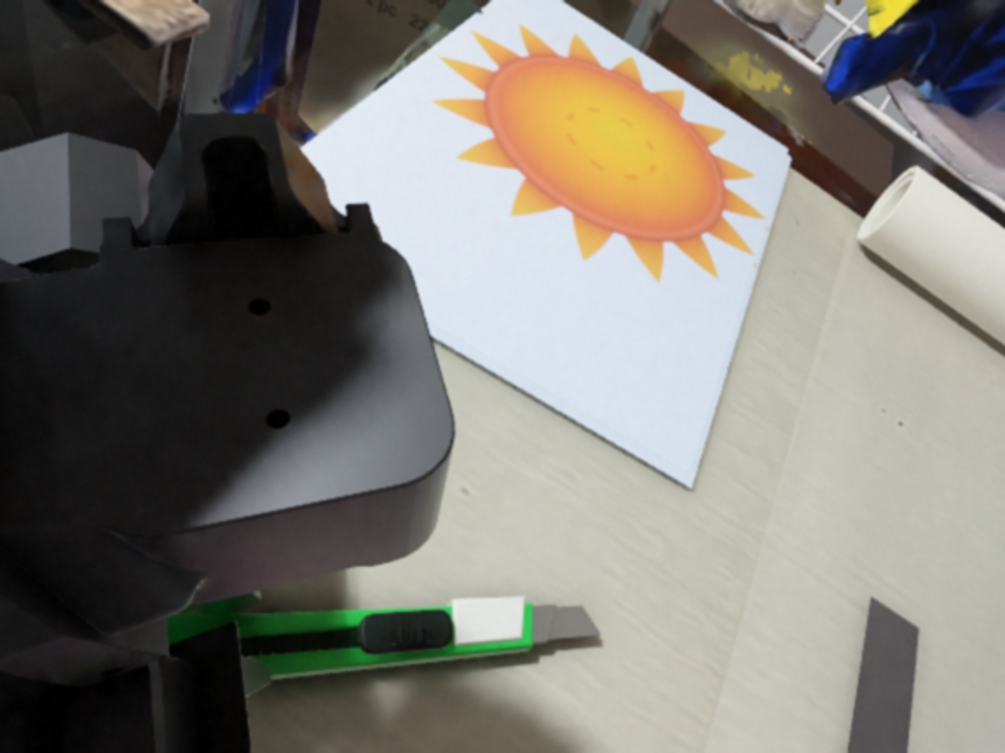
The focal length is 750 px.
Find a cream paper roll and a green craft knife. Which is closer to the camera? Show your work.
Cream paper roll: pixel (969, 260), depth ≈ 46.4 cm
Green craft knife: pixel (400, 637), depth ≈ 22.3 cm
Depths: 22.3 < 46.4
Closer: green craft knife
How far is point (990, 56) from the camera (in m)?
0.470
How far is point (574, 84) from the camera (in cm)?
45.3
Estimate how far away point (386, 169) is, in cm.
34.2
